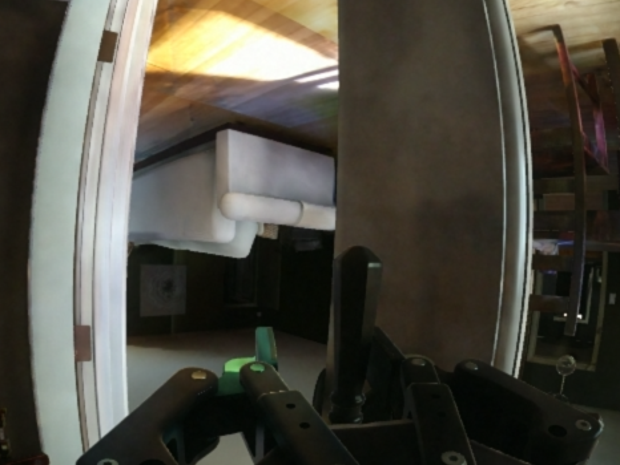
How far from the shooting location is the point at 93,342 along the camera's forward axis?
77.6 cm

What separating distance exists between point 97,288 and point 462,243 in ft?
2.744

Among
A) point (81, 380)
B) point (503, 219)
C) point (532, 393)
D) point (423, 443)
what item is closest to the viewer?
point (423, 443)

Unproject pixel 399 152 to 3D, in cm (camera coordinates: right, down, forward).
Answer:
(5.0, -4.4, 20.8)

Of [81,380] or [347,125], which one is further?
[81,380]

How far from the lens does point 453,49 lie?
0.603ft

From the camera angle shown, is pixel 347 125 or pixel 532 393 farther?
pixel 347 125

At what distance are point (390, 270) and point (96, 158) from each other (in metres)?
0.820

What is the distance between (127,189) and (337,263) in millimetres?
839

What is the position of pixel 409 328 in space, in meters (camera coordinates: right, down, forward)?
(0.053, 0.051, 0.197)

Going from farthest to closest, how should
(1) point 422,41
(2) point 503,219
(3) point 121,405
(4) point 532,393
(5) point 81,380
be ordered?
(3) point 121,405 → (5) point 81,380 → (1) point 422,41 → (2) point 503,219 → (4) point 532,393

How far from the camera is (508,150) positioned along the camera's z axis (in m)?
0.167

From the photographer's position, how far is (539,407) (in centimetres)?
9.3

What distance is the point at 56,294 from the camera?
2.254ft

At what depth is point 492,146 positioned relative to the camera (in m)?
0.170

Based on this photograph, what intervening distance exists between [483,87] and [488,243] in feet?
0.255

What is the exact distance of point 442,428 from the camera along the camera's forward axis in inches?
3.30

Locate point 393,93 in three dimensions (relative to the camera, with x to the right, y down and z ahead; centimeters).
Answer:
(4.9, -8.0, 21.1)

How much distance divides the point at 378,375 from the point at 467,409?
40 millimetres

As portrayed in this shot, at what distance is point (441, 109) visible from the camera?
190mm

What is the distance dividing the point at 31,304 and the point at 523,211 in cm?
85.4

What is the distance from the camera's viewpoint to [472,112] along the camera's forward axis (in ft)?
0.581

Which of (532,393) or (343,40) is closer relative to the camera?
(532,393)
